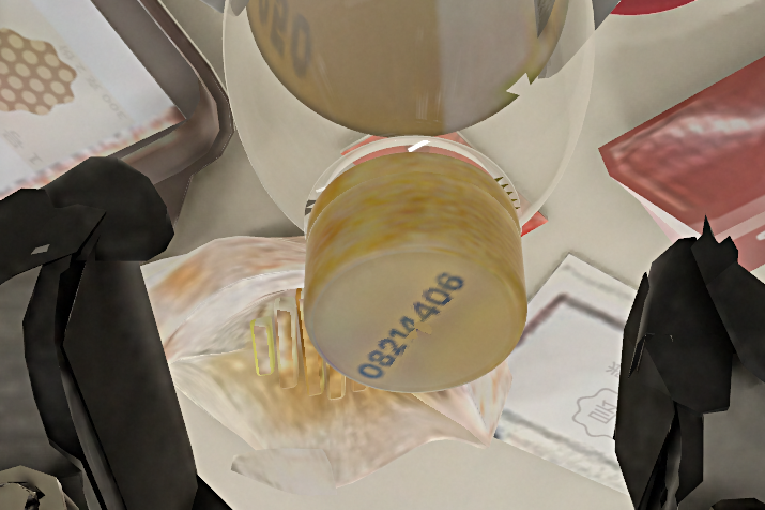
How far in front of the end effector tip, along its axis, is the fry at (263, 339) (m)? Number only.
0.195
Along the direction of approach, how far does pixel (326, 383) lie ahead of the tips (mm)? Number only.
191
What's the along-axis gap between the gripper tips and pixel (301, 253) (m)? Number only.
0.198
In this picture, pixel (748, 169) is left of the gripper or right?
right
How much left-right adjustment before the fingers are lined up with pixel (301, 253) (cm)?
left by 4.1
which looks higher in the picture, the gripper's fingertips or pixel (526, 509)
The gripper's fingertips
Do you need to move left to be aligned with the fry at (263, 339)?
Yes
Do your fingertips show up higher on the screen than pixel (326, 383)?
Yes
